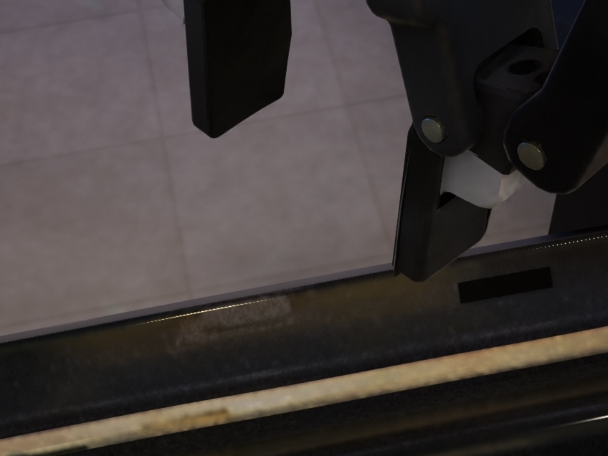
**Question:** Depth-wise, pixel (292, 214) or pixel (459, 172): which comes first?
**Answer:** pixel (459, 172)

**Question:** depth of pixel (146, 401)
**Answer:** 0.54 m

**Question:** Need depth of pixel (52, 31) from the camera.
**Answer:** 1.54 m

